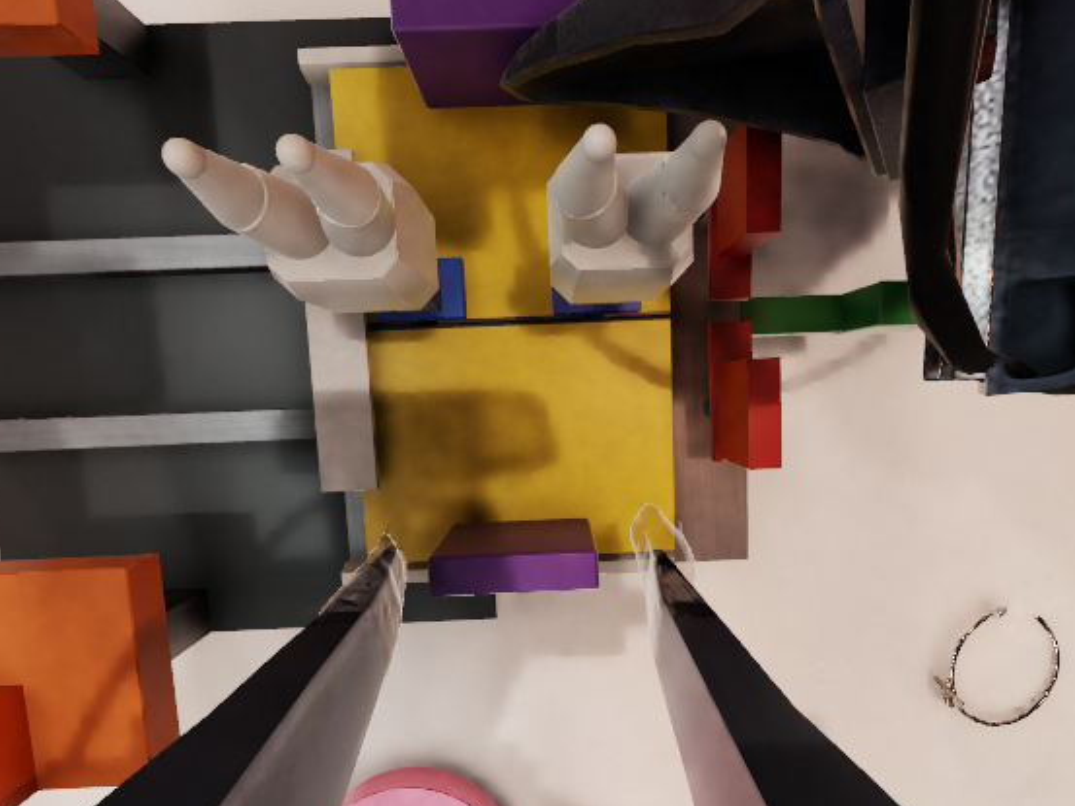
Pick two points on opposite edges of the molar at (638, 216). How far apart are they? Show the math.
Actual span ≈ 2.5 cm
Opposite edges: (636, 153), (641, 300)
Apparent span = √((641 − 636)² + (300 − 153)²) = 147 px
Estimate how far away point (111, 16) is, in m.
0.126
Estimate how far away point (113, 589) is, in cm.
9.1
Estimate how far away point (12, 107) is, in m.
0.138
